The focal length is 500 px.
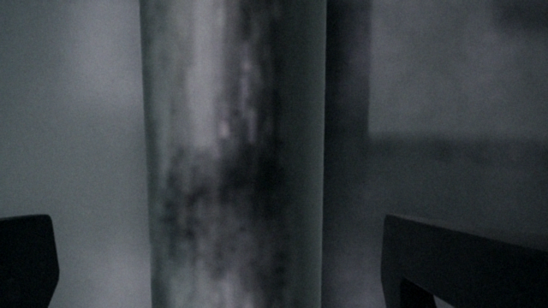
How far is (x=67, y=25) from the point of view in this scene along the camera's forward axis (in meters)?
0.136

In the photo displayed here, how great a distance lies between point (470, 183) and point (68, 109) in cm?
11.0

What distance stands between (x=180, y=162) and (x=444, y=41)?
0.072m

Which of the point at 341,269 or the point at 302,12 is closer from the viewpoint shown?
the point at 302,12

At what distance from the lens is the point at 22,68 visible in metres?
0.140

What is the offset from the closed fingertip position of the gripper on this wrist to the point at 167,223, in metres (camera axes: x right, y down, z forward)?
(-0.011, -0.004, 0.001)

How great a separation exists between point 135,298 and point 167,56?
0.272 feet

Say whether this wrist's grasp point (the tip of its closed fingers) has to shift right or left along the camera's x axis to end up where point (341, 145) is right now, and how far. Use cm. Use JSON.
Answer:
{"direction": "right", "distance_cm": 2.8}

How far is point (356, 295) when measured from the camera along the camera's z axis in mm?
137

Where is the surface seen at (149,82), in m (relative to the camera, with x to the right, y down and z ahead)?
(-0.025, -0.014, 0.100)

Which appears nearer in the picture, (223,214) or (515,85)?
(223,214)

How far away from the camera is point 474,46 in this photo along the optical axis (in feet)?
0.401

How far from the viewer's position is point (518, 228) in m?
0.128

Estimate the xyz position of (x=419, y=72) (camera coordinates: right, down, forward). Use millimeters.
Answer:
(36, -20, 125)

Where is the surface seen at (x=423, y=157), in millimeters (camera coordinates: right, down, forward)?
(38, 1, 129)

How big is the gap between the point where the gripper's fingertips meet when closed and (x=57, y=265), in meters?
0.033

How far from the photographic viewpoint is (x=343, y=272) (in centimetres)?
13.7

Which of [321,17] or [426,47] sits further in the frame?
[426,47]

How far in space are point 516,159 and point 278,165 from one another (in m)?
0.066

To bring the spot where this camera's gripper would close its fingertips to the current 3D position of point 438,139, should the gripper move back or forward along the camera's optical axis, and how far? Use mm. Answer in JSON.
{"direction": "forward", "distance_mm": 27}

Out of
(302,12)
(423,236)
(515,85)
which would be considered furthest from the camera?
(515,85)

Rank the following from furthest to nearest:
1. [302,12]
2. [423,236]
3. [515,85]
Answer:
1. [515,85]
2. [302,12]
3. [423,236]

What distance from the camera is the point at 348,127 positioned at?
0.426 feet

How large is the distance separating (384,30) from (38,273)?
9.4 cm

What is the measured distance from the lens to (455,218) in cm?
13.0

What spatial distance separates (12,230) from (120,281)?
68 mm

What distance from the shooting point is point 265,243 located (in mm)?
98
